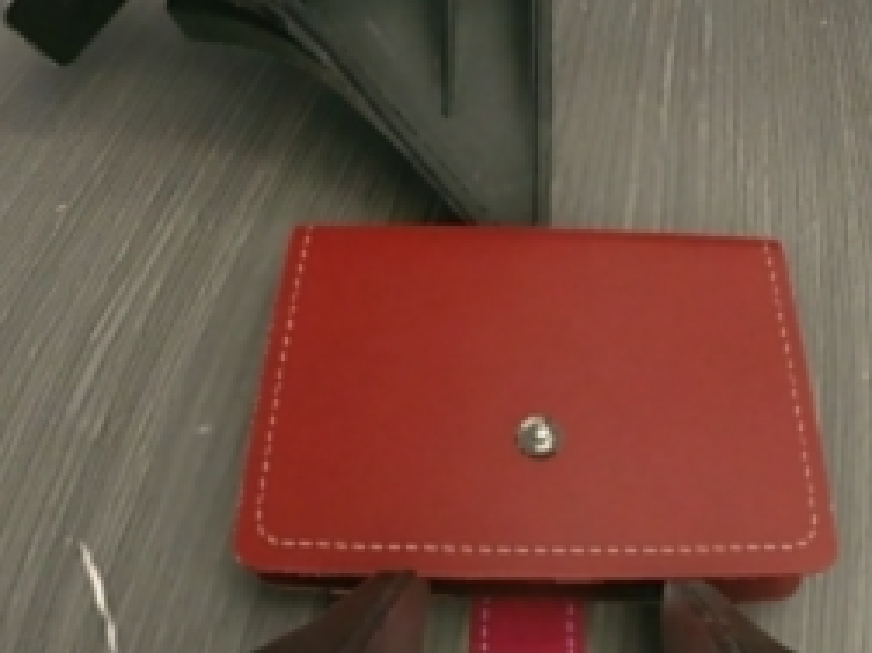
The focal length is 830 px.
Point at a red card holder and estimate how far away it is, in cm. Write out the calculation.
Location: (696, 442)
Opposite edges: (247, 449), (823, 449)
Apparent span = 823 - 247 = 576 px
Real span: about 10.5 cm
Distance from the camera = focal length * real span / apparent span = 830 * 10.5 / 576 = 15.1 cm
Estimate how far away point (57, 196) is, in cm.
20.2
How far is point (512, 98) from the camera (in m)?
0.180
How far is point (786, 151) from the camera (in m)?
0.216
